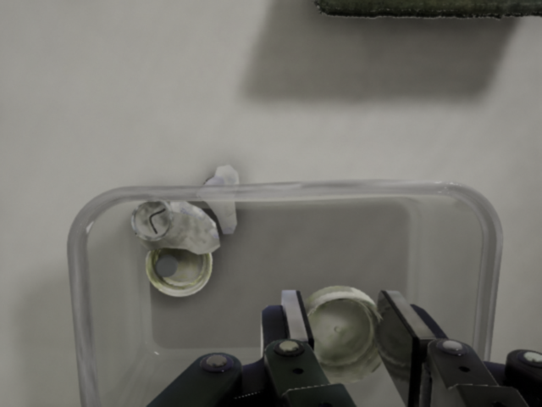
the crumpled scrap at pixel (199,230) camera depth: 22.1 centimeters
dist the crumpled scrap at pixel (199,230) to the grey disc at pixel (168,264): 2.3 centimeters
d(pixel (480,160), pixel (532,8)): 7.6 centimeters
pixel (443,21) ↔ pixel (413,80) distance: 2.9 centimeters
